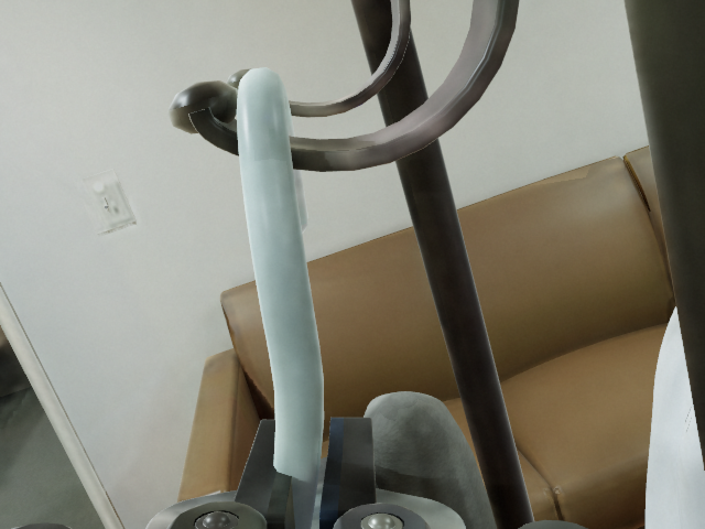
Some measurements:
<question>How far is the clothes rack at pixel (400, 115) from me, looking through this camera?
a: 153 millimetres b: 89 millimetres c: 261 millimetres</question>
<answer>c</answer>
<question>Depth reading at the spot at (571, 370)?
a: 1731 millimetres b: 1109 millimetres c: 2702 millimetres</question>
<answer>a</answer>
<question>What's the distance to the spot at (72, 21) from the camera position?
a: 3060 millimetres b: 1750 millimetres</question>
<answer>b</answer>
